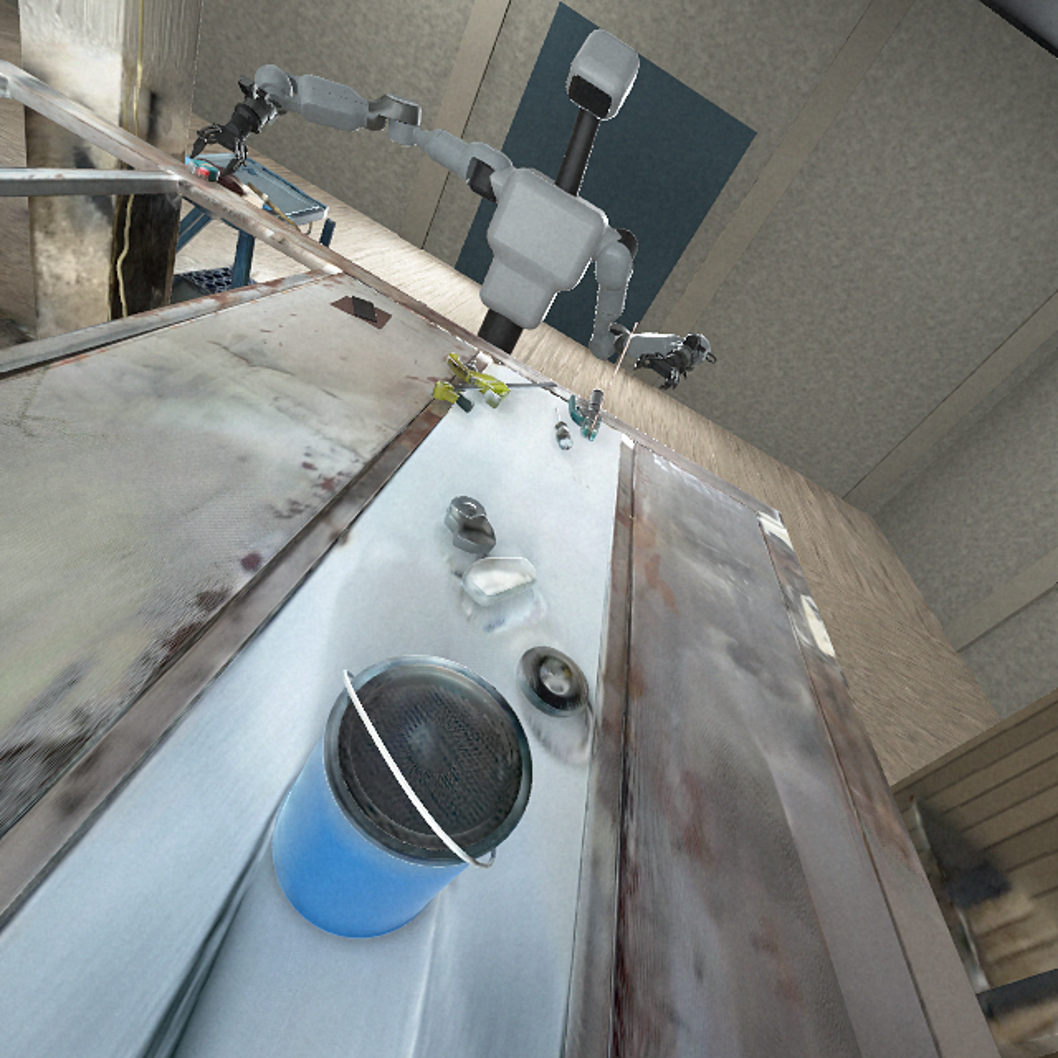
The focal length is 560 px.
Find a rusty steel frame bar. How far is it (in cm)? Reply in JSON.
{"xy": [238, 215], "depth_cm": 144.2}
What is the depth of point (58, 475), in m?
0.64
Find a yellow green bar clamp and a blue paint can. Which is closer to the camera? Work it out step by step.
Yellow green bar clamp: at (491, 395), depth ≈ 125.3 cm
Blue paint can: at (339, 875), depth ≈ 39.5 cm
Compare the depths: 39.5 < 125.3
Closer to the camera: blue paint can
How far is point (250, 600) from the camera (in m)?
0.64
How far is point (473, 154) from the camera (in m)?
1.57
